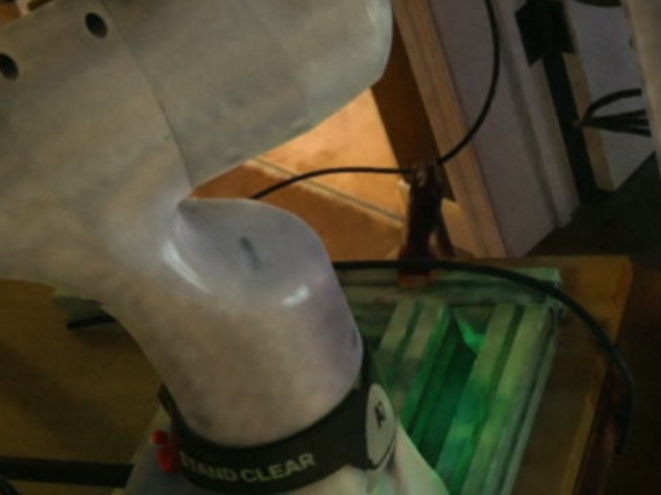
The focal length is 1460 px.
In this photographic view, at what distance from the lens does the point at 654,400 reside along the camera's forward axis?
1965 millimetres

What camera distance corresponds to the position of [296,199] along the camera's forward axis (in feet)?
8.574

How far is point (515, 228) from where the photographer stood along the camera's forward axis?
7.399 ft

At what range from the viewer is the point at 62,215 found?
2.136 feet

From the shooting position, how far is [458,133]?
2135 millimetres

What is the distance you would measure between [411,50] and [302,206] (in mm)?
580

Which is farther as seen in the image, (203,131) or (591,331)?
(591,331)

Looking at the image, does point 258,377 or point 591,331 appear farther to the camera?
point 591,331

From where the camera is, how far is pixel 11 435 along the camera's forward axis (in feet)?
3.698

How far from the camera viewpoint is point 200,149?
665mm

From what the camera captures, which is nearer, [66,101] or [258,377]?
[66,101]

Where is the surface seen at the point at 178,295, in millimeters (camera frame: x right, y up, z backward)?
(-72, -23, -694)

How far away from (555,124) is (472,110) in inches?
7.45

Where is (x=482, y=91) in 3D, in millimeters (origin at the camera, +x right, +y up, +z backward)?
(220, 226, -2117)

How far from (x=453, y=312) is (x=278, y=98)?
15.95 inches

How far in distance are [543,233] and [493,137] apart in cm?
22.1

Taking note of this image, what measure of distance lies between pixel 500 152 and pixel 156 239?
60.73 inches

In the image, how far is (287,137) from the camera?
69.4 cm

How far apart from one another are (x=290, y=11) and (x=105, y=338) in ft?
1.920

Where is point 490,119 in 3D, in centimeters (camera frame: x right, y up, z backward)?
(23.5, 18.8, -214.6)

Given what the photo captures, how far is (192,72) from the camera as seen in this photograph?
2.123 feet

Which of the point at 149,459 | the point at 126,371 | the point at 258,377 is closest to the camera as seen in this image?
the point at 258,377

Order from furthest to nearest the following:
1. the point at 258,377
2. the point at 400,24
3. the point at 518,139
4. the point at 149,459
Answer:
the point at 518,139 > the point at 400,24 > the point at 149,459 > the point at 258,377
